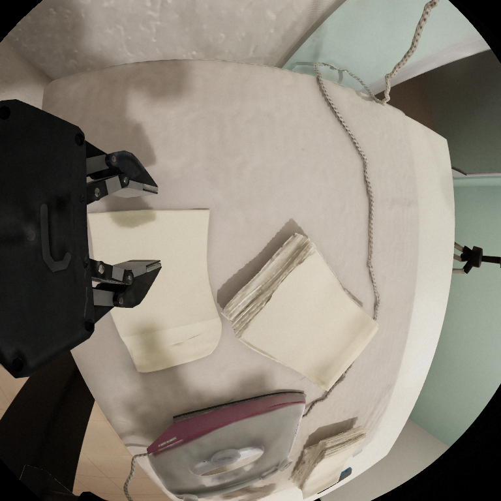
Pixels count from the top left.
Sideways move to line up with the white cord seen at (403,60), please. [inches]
right 9.1 in
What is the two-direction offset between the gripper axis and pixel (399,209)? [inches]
right 12.7 in and up 1.3 in
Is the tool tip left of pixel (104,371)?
no
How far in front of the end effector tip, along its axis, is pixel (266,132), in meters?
0.100 m
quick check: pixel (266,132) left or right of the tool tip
right
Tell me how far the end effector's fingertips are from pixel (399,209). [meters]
0.383 m
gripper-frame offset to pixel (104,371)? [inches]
left 3.8 in, down 6.6 in and forward 0.7 in
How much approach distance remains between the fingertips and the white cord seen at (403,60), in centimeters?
1.3 cm
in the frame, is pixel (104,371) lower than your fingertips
yes
